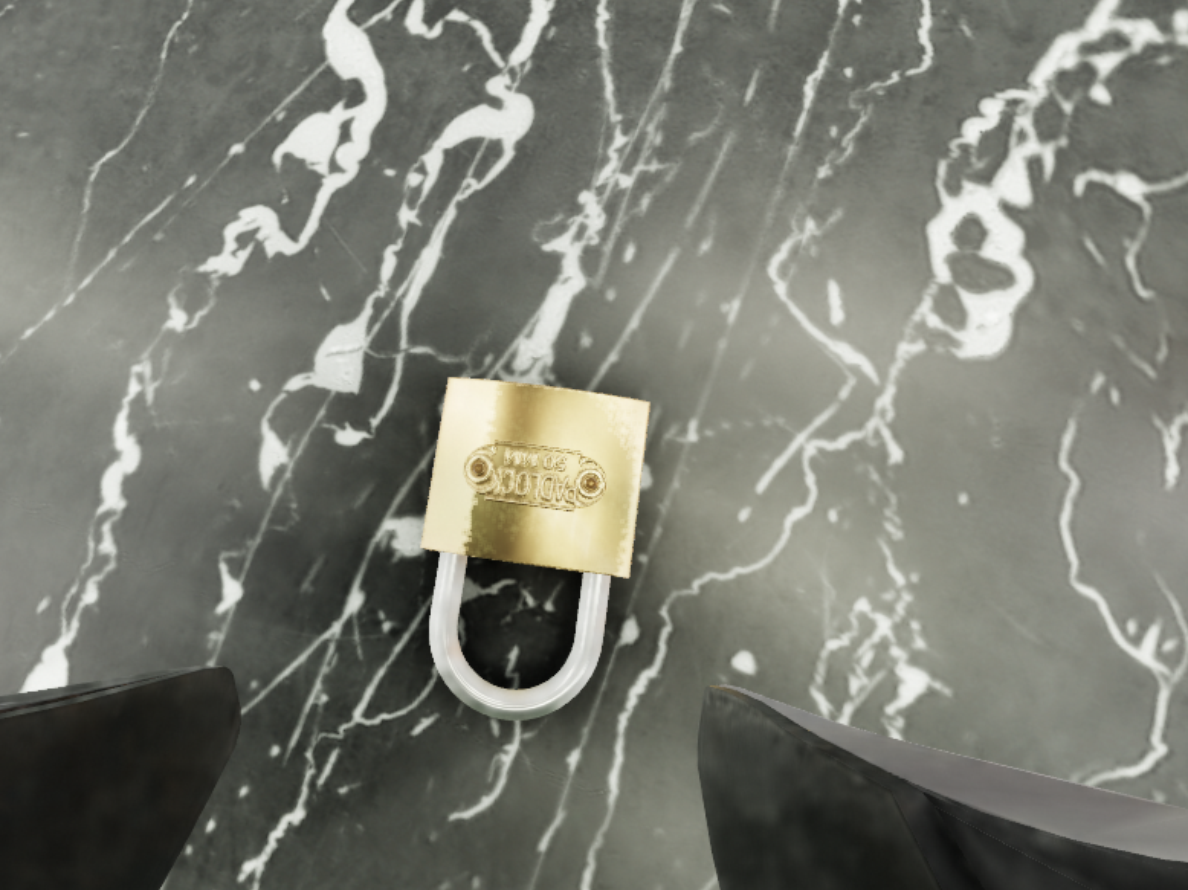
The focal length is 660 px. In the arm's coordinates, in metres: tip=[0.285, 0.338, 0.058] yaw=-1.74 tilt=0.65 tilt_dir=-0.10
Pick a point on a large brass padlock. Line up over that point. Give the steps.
Large brass padlock: pixel (507, 474)
Spot straight below the gripper: (517, 612)
Error right in the picture ≈ 0.000 m
Error up in the picture ≈ 0.031 m
Picture right, in the arm's axes = (cos(yaw), sin(yaw)) = (cos(-1.74), sin(-1.74)) = (-0.168, -0.986)
Picture up, in the arm's axes = (-sin(yaw), cos(yaw)) = (0.986, -0.168)
Move = error right · picture right + error up · picture up = 0.000 · (-0.168, -0.986) + 0.031 · (0.986, -0.168) = (0.031, -0.005) m
Target = tip + move = (0.285, 0.338) + (0.031, -0.005) = (0.316, 0.333) m
Length of the move = √(0.031² + (-0.005)²) = 0.031 m
Lined up already (within 0.02 m)? 0.031 ≥ 0.02, so no
